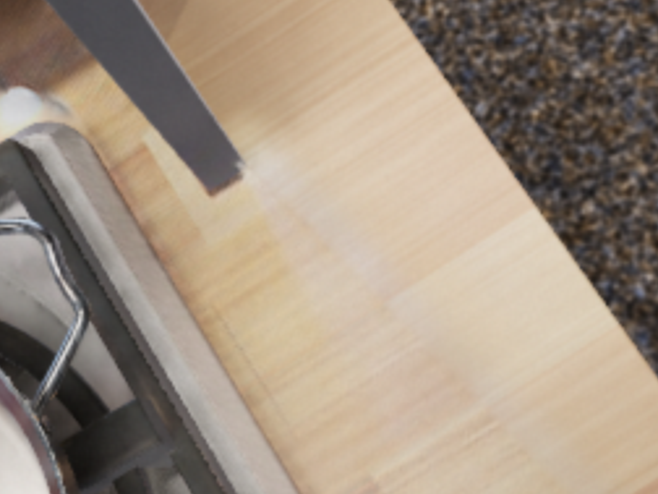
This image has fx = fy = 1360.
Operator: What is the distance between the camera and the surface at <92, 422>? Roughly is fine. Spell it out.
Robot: Twenty-six centimetres.
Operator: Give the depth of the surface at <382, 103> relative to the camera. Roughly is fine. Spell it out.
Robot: Twenty-nine centimetres.
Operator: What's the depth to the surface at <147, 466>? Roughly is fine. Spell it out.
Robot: Twenty-six centimetres.
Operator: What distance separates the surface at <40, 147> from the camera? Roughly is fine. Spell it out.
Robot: Twenty-nine centimetres.
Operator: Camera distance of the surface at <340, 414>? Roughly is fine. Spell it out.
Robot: Twenty-eight centimetres.
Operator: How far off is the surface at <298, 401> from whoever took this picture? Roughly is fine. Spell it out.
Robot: Twenty-eight centimetres.
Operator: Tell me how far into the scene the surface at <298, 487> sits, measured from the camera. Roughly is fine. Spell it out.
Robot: Twenty-eight centimetres.
